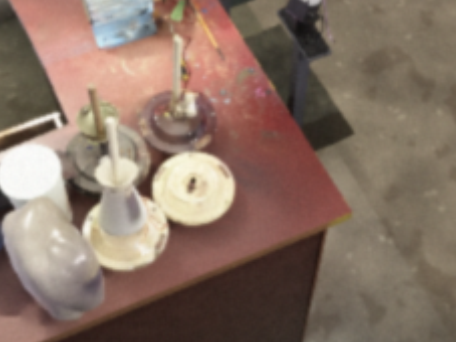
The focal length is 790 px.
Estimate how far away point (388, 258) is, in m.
3.064
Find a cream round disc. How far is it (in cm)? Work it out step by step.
Position in the image: (211, 188)
Edges: (153, 189), (234, 189)
Apparent span = 234 - 153 = 81 px
True span ≈ 20.6 cm
Depth = focal length · true span / apparent span = 790 · 20.6 / 81 = 200.9 cm
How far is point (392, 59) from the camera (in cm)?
360.9
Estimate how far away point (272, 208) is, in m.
2.020
